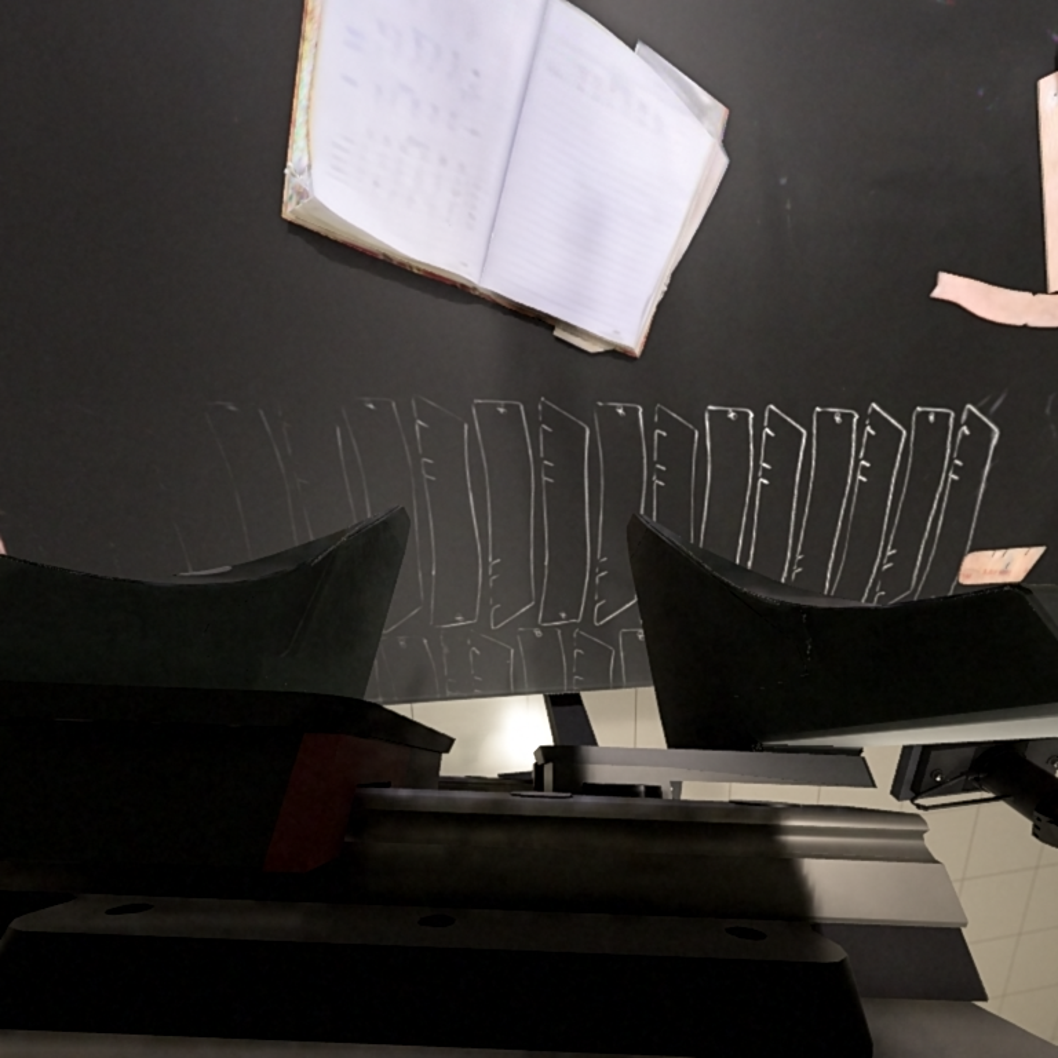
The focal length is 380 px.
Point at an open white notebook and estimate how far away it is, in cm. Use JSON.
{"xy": [559, 149], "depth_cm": 30.3}
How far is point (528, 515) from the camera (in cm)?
38.6
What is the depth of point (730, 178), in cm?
33.1
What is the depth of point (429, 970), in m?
0.02
